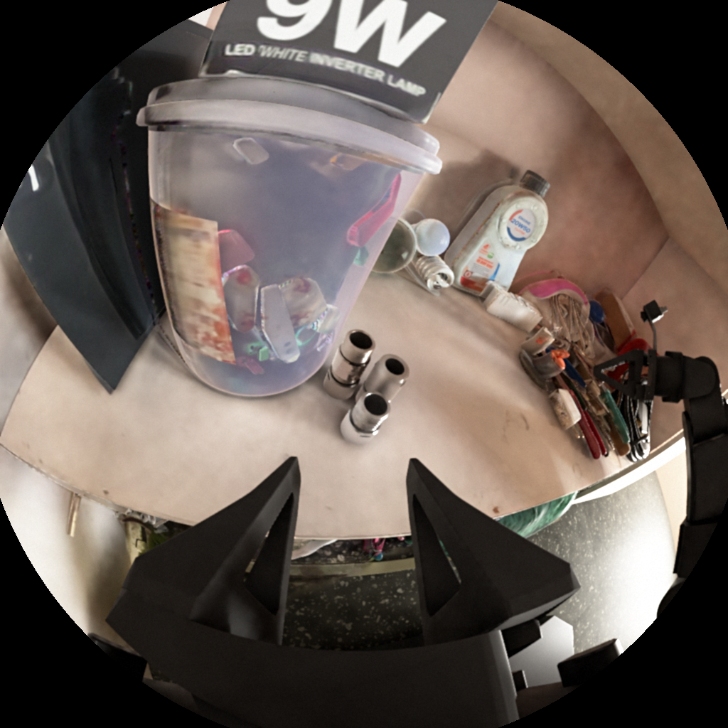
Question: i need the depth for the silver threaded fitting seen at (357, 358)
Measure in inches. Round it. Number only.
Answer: 7

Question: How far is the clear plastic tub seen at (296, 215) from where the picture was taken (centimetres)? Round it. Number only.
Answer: 9

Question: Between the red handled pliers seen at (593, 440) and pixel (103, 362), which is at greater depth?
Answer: red handled pliers seen at (593, 440)

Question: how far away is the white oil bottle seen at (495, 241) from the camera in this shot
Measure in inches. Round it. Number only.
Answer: 14

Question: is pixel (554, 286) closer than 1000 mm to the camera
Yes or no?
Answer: yes

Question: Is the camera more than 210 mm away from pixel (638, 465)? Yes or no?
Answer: yes

